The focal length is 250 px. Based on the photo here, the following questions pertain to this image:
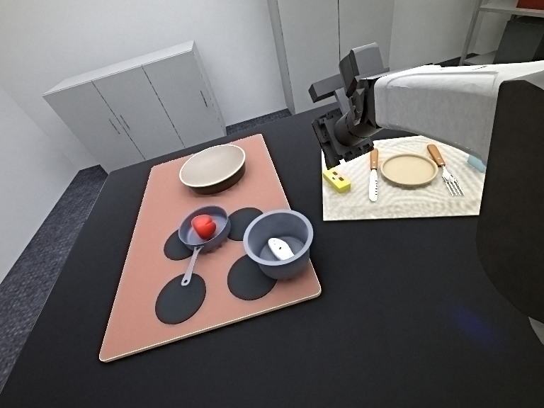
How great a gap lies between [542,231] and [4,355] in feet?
7.074

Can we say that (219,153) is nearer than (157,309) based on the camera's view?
No

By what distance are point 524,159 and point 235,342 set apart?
0.437 m

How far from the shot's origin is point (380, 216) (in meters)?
0.538

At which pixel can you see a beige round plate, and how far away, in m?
(417,169), 0.606 m

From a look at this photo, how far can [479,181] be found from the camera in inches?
21.52

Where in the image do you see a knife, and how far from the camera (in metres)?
[372, 161], 0.657 metres

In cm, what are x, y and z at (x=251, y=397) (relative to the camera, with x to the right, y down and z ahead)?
(-3.1, 28.2, 36.3)

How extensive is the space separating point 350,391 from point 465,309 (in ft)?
0.709

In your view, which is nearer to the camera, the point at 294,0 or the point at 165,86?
the point at 294,0

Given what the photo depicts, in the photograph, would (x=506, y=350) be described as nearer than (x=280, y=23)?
Yes

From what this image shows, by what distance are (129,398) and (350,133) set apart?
562mm

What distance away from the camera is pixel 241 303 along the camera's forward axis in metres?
0.458

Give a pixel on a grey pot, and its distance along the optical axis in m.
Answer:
[299,228], 0.496 m

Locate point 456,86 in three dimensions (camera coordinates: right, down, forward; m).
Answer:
(0.131, -0.083, 0.177)

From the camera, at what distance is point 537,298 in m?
0.129

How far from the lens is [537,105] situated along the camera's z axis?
107 millimetres

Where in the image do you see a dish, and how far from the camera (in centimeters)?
(202, 177), 74.6 centimeters

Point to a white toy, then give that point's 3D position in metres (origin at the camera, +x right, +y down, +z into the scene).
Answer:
(285, 252), at (0.027, 0.095, 0.489)

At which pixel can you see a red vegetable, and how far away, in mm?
(198, 223), 550 mm

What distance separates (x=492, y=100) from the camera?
143mm

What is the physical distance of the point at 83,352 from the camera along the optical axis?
0.469 metres

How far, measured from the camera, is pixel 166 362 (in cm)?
42.3
